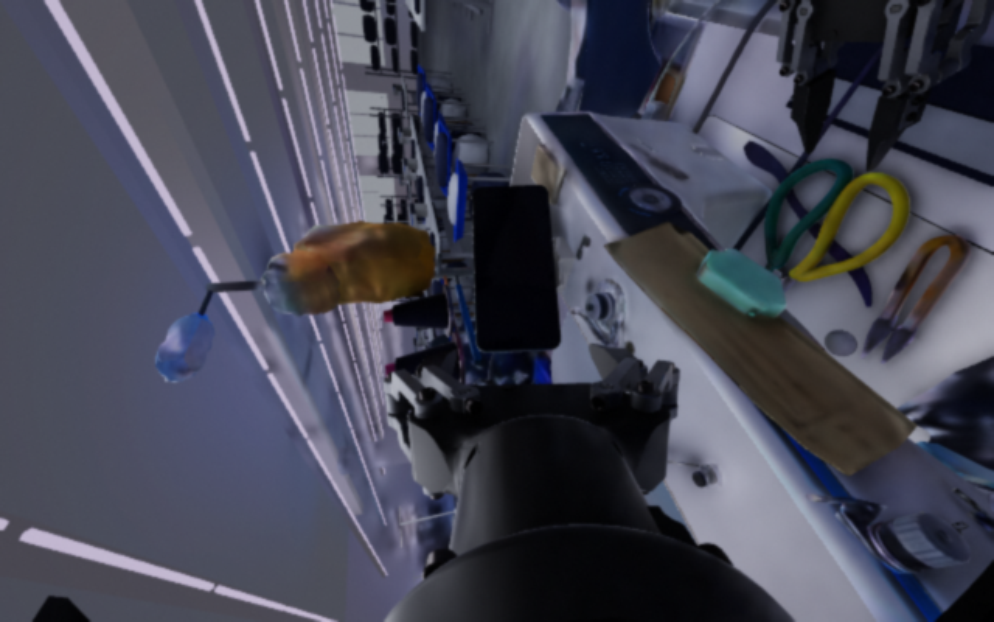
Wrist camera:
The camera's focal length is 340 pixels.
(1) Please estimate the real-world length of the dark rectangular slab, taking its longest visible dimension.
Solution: 16.1 centimeters
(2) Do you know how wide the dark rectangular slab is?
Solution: 7.3 centimeters
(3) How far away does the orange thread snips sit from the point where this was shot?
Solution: 25.4 centimeters
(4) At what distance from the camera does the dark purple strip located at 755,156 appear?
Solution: 36.2 centimeters
